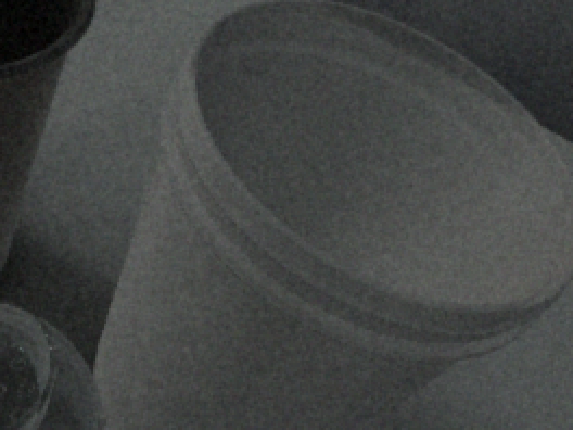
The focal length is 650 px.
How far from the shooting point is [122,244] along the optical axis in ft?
0.90

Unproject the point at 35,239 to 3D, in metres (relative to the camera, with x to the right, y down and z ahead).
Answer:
(-0.104, 0.010, 0.257)

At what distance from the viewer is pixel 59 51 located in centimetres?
14.8

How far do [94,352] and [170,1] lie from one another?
0.25 metres

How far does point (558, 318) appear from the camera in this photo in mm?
355

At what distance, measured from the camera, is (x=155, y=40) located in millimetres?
372

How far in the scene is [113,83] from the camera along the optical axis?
0.34 m

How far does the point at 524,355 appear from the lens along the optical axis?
32.8 cm

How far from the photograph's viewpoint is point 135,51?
359mm

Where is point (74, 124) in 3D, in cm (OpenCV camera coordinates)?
(-10.4, -4.4, 30.5)

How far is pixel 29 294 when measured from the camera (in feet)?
0.79

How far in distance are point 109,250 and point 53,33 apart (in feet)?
0.35

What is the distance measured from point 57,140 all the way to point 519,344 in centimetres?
24.2
